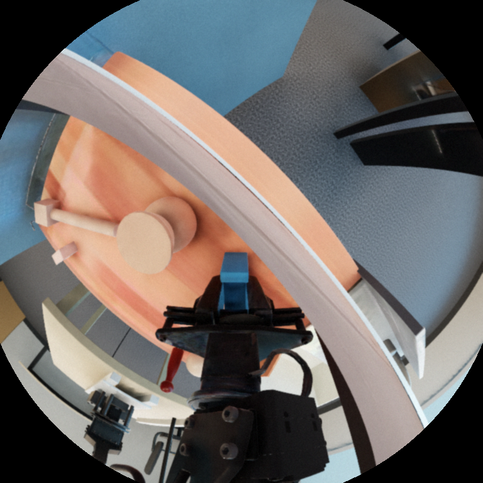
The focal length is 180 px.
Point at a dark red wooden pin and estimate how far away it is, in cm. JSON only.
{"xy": [166, 383], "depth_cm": 15.3}
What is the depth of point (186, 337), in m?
0.097
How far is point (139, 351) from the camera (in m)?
1.042
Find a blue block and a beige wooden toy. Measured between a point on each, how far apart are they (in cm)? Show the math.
Blue block: at (238, 273), depth ≈ 12.3 cm
Beige wooden toy: at (53, 216), depth ≈ 12.5 cm
Offset in the image plane ≈ 21.9 cm
Depth offset = 12.5 - 12.3 = 0.2 cm
Total distance = sqrt(offset in the image plane^2 + depth offset^2) = sqrt(21.9^2 + 0.2^2) = 21.9 cm
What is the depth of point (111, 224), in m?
0.139
